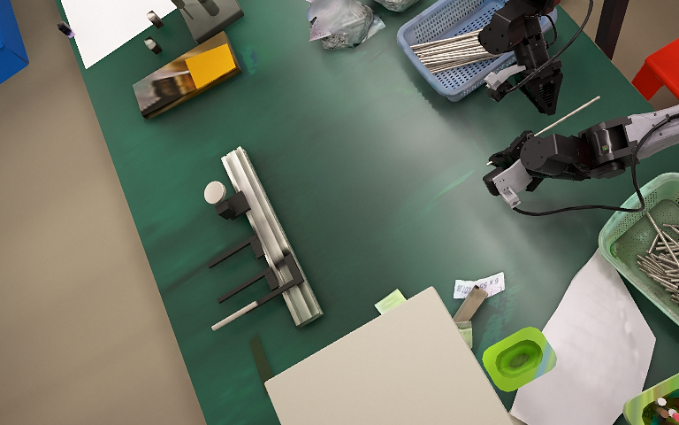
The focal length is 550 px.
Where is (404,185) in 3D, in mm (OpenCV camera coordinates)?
(152, -63, 1296)

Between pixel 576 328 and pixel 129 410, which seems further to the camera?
pixel 129 410

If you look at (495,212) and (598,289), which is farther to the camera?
(495,212)

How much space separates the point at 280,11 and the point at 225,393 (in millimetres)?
1026

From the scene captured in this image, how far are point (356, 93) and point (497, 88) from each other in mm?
434

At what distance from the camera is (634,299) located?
108.6 cm

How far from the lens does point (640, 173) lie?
1.151 m

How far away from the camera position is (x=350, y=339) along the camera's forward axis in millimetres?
694

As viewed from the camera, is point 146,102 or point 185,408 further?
point 185,408

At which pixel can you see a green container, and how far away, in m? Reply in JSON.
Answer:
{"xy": [505, 355], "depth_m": 0.863}

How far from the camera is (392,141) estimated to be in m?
1.338

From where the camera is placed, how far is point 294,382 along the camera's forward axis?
2.290ft

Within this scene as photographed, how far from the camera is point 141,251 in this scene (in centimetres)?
235.5

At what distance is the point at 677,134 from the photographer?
836 mm

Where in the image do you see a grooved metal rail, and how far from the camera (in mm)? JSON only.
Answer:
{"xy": [234, 162], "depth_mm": 1415}

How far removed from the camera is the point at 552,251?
115.7 cm

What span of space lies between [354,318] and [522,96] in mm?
635

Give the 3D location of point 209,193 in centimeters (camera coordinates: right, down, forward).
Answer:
(-31.2, -4.6, 133.2)

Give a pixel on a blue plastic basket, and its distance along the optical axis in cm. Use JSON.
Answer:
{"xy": [407, 31], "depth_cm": 131.2}

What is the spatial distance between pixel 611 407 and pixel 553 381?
107mm
